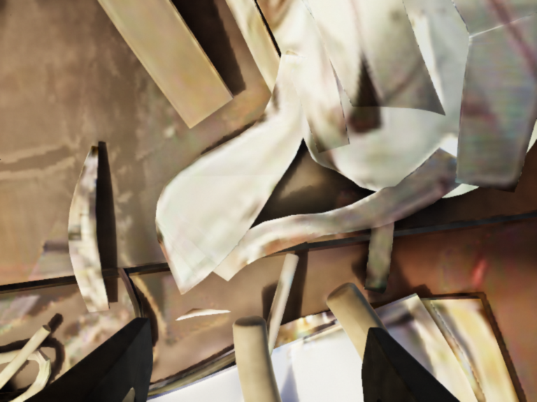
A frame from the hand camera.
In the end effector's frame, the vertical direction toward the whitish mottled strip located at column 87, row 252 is down.
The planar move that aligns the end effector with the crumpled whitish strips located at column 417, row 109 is 4.9 cm to the right and 3.3 cm up.
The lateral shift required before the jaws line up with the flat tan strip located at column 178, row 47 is 3.0 cm to the left.
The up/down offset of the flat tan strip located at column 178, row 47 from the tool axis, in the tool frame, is 4.8 cm up.
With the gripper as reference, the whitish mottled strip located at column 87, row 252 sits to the left.
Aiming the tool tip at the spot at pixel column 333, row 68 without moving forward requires 2.2 cm to the right and 4.4 cm up.
